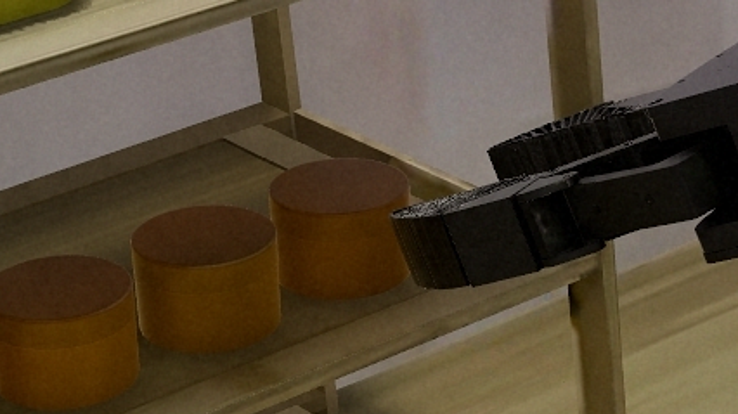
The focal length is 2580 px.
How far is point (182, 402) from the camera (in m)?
0.878
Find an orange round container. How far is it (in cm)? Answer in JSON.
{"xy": [234, 317], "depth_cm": 90.5}
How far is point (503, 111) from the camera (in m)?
1.211
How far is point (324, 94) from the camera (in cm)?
114.9
